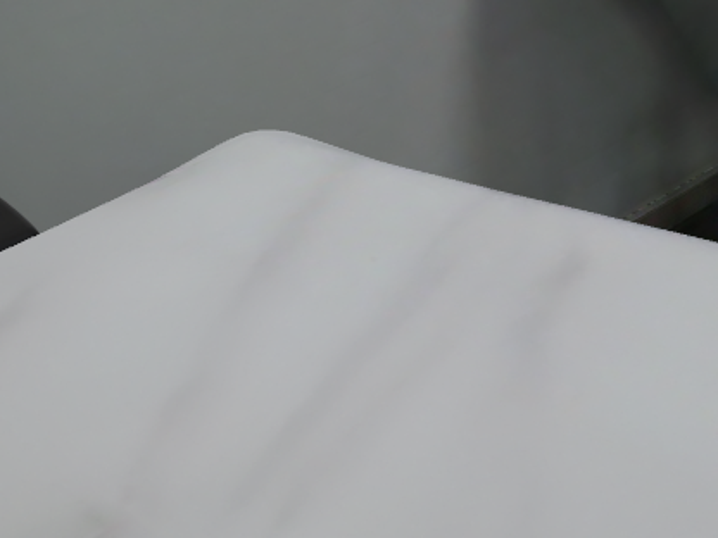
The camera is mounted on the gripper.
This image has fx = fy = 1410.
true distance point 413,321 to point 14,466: 154 millimeters.
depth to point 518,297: 543 millimeters.
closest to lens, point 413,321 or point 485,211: Point 413,321.
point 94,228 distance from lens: 664 millimeters.
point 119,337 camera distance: 560 millimeters.
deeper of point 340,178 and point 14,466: Point 340,178.
